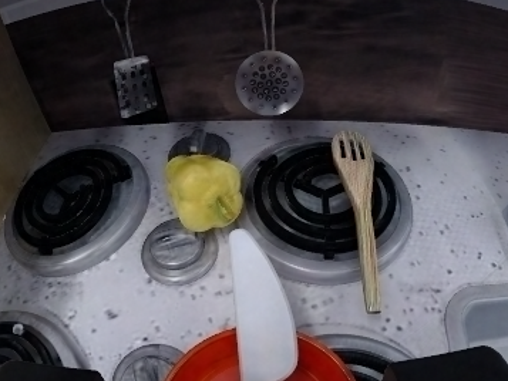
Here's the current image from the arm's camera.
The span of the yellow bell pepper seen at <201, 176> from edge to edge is 47mm.
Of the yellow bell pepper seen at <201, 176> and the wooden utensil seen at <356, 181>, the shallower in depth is the yellow bell pepper.
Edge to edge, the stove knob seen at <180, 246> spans 31mm.
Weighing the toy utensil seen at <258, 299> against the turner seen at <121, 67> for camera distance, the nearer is the toy utensil.
